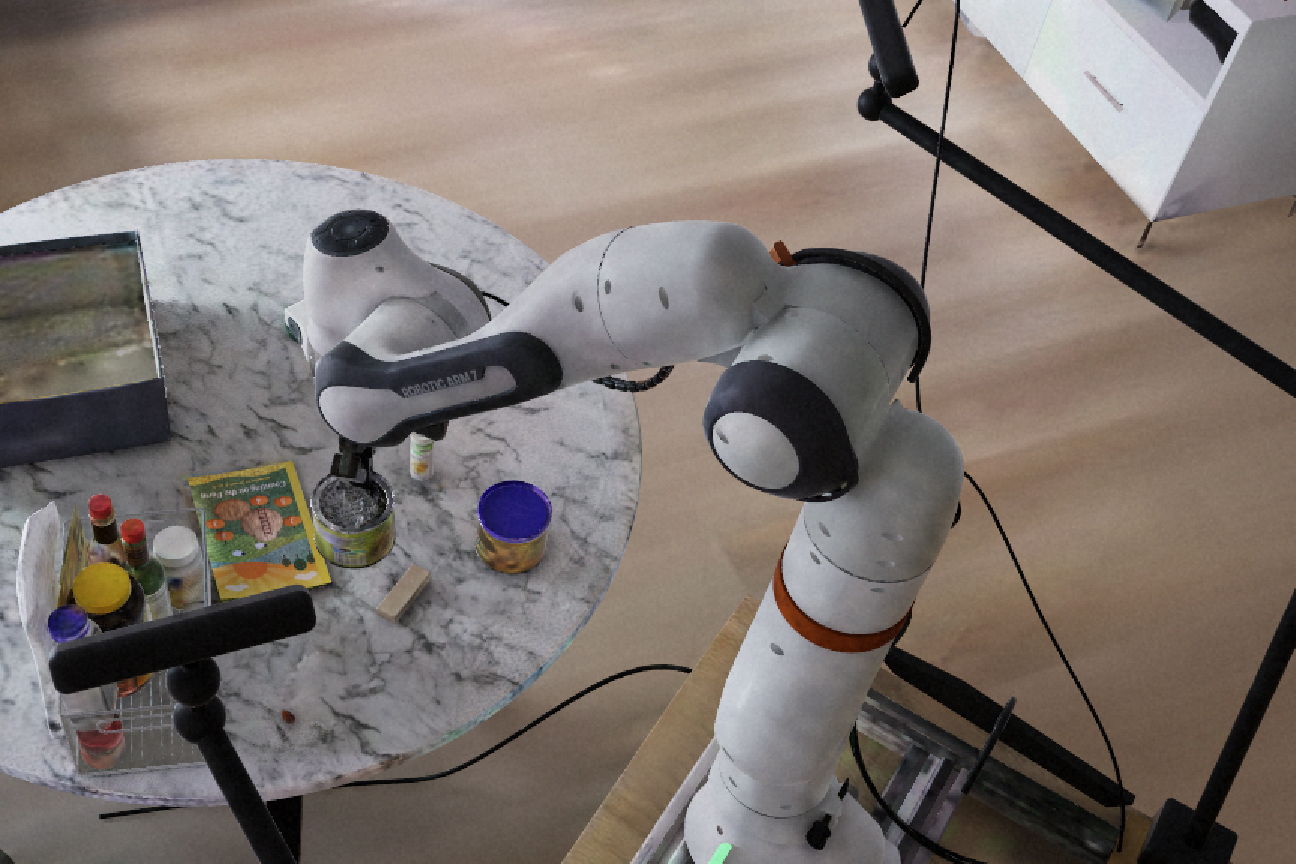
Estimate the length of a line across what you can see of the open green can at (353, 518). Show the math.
Real size: about 8.7 cm
Opposite edges: (351, 484), (357, 568)
Apparent size = sqrt((357 - 351)^2 + (568 - 484)^2) = 84 px
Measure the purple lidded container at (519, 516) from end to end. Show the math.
Real size: about 8.7 cm
Opposite edges: (477, 511), (551, 511)
Apparent size = 551 - 477 = 74 px
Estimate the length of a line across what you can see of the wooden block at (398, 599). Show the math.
Real size: about 7.6 cm
Opposite edges: (383, 619), (422, 570)
Apparent size = sqrt((422 - 383)^2 + (619 - 570)^2) = 63 px
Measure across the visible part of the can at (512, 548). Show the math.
Real size: about 8.5 cm
Opposite edges: (475, 542), (545, 554)
Apparent size = sqrt((545 - 475)^2 + (554 - 542)^2) = 71 px
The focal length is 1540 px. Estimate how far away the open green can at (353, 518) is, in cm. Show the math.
Depth = focal length * real size / apparent size = 1540 * 8.7 / 84 = 159.5 cm
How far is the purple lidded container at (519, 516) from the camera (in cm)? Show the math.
Depth = focal length * real size / apparent size = 1540 * 8.7 / 74 = 181.1 cm
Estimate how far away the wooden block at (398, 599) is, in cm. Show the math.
Depth = focal length * real size / apparent size = 1540 * 7.6 / 63 = 185.8 cm
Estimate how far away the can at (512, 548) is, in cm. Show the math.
Depth = focal length * real size / apparent size = 1540 * 8.5 / 71 = 184.4 cm
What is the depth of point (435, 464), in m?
1.920
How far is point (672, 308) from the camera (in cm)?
111.5
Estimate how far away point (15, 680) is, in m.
1.675
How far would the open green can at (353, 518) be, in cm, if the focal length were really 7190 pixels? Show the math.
Depth = focal length * real size / apparent size = 7190 * 8.7 / 84 = 744.7 cm
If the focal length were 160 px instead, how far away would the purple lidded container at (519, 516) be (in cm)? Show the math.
Depth = focal length * real size / apparent size = 160 * 8.7 / 74 = 18.8 cm
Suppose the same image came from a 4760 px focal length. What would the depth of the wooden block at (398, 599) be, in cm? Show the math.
Depth = focal length * real size / apparent size = 4760 * 7.6 / 63 = 574.2 cm
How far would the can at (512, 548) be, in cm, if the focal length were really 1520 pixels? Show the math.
Depth = focal length * real size / apparent size = 1520 * 8.5 / 71 = 182.0 cm
